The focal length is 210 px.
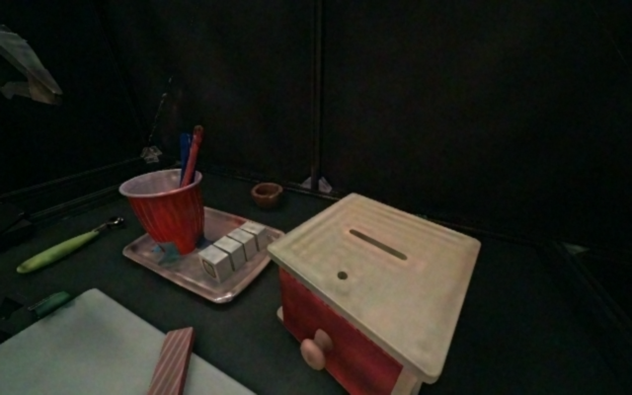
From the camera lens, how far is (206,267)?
0.284 metres

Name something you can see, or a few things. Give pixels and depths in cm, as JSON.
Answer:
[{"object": "small reddish brown bowl", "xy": [262, 191], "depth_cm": 48.7}, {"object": "salmon", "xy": [175, 369], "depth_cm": 18.8}, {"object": "red cup", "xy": [173, 222], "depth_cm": 29.0}, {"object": "white block", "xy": [238, 252], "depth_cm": 29.4}, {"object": "wooden box", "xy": [393, 268], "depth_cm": 17.6}]

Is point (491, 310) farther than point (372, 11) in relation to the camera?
No

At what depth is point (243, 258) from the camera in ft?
1.008

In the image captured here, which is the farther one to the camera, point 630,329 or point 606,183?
point 606,183

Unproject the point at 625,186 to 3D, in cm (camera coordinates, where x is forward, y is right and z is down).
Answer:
(29.9, 43.8, -1.6)

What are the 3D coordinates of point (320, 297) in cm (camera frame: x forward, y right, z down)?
(16.0, 0.3, 7.6)

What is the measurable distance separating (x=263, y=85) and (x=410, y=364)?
50.2cm

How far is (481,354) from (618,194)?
12.84 inches

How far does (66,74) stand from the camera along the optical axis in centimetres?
50.7

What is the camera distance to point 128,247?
327mm

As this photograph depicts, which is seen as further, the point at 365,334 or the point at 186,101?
the point at 186,101

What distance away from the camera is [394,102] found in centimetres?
36.9

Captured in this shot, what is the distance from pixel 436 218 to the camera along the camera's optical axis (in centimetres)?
40.9

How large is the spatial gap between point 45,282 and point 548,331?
0.635 metres

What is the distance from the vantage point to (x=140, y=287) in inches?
11.16

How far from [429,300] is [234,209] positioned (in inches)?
15.69

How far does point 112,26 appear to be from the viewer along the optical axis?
1.809ft
